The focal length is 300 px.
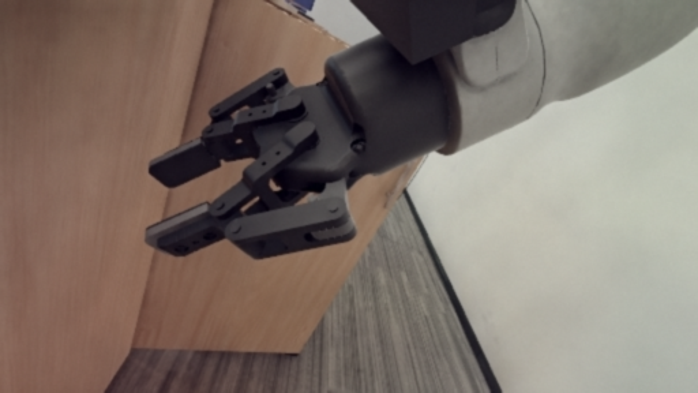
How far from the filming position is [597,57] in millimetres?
156

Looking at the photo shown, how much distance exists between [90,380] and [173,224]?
1.962 ft

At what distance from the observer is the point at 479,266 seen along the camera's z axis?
1.522 m

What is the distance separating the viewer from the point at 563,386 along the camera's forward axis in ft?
3.212

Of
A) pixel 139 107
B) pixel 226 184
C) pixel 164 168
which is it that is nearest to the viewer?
pixel 164 168

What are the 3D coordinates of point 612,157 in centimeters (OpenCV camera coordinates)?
(97.4, -14.4, 111.1)

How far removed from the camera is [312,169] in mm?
153

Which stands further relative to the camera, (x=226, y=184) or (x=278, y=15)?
(x=226, y=184)

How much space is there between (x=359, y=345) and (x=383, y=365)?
0.107 m

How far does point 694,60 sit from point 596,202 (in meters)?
0.531

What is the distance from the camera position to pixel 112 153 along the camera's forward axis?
309 millimetres

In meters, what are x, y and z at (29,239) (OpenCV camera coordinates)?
(-0.257, 0.035, 0.242)

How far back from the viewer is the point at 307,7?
54.5 centimetres

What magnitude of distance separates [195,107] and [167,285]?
0.406m

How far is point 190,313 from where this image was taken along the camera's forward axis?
70.8 centimetres

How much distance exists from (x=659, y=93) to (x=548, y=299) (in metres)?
0.819

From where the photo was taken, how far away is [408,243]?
1.941 meters

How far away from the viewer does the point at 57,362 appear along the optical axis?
14.80 inches

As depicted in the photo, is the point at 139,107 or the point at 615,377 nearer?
the point at 139,107

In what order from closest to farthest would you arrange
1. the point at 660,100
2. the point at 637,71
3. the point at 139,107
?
1. the point at 139,107
2. the point at 660,100
3. the point at 637,71

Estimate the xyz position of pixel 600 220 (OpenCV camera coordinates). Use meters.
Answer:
(0.893, 0.085, 1.068)

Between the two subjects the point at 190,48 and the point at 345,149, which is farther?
the point at 190,48

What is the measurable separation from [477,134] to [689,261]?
3.593 ft
